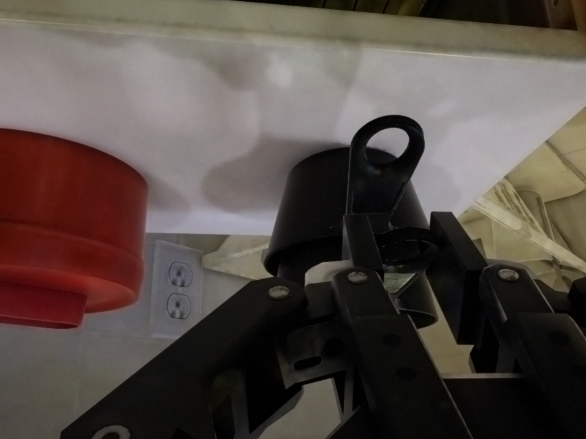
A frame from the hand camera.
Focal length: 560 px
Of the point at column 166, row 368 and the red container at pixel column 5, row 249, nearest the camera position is the point at column 166, row 368.
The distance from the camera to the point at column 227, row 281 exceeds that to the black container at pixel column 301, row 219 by 0.501 meters.
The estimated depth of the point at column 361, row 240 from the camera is 0.150 meters.
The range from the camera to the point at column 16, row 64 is 0.199 meters.
